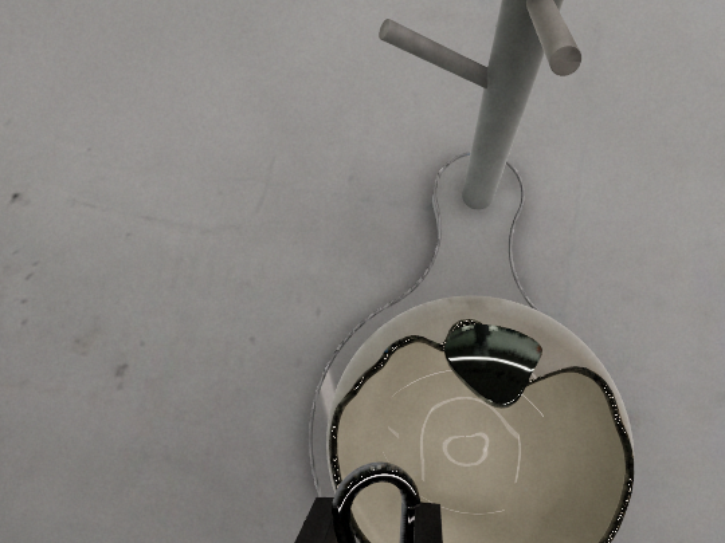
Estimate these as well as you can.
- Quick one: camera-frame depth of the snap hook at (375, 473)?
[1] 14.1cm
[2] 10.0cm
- 1
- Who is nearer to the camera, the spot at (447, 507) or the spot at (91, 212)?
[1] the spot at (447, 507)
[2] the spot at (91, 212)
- 1
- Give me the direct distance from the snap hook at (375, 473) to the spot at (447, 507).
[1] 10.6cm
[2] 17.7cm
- 2
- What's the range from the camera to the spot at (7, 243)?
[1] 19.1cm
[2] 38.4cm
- 2
